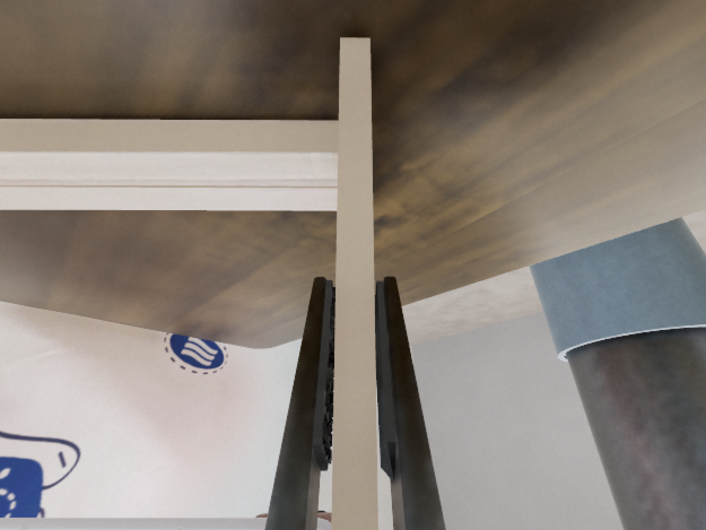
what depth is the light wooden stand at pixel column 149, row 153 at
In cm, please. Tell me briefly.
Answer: Close to 15.5cm.
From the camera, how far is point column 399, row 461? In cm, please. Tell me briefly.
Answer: The camera is 6.7cm from point column 399, row 461.
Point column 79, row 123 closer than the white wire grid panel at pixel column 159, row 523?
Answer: Nope
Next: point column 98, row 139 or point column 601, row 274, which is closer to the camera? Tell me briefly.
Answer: Point column 98, row 139, by the look of it.
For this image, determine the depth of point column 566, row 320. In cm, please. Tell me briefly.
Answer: Depth: 37.2cm.
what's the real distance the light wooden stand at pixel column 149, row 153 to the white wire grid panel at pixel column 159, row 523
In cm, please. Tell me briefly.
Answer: roughly 15.5cm
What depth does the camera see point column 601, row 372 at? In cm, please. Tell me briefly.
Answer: I'd estimate 33.4cm.
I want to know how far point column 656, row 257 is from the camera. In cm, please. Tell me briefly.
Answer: Depth: 32.8cm.
